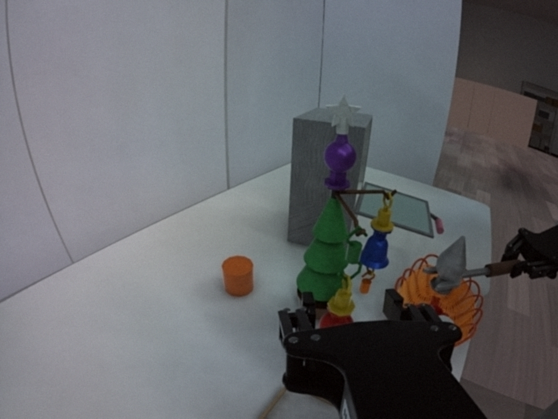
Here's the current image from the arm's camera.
Q1. how far away is the orange lid at (241, 271) from the camera in this shot
I need it in cm.
A1. 36.6 cm.

Q2. How far off is the star at (343, 119) from the bell at (369, 259) in cm?
A2. 16.9 cm.

Q3. I'm wondering how far the purple ornament at (344, 156) is from pixel (364, 136). I need it in cm.
A3. 13.7 cm.

Q4. Which of the bell at (369, 259) and the star at (343, 119) is at the greater distance from the camera?
A4. The bell.

Q5. Estimate how far pixel (304, 211) lies from the orange lid at (241, 271) in the physical scene. I need it in cm.
A5. 15.0 cm.

